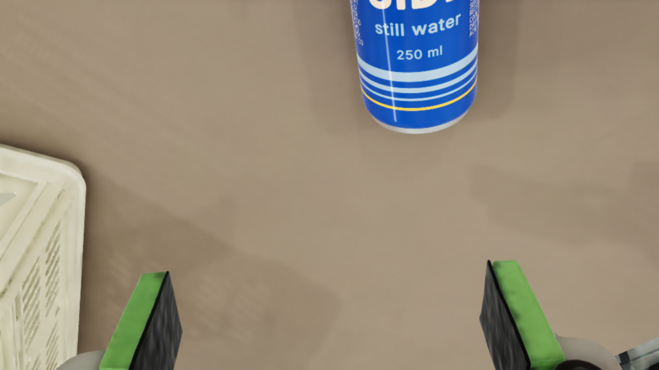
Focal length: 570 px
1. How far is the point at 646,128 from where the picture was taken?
The camera sees the point at 646,128 at a depth of 31.0 centimeters.
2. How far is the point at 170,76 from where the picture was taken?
The camera sees the point at 170,76 at a depth of 30.1 centimeters.
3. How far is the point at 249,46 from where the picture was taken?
The camera sees the point at 249,46 at a depth of 28.7 centimeters.
